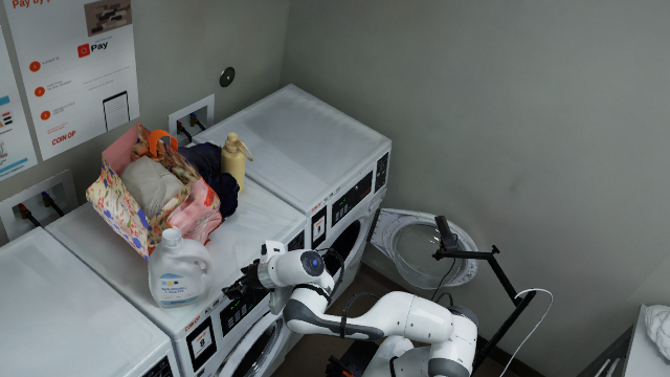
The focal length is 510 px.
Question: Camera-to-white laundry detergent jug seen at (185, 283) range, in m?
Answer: 1.53 metres

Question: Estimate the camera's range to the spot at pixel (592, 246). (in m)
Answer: 2.31 metres

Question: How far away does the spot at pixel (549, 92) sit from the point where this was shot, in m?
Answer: 2.07 metres

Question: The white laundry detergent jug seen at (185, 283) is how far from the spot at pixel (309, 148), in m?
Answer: 0.97 metres

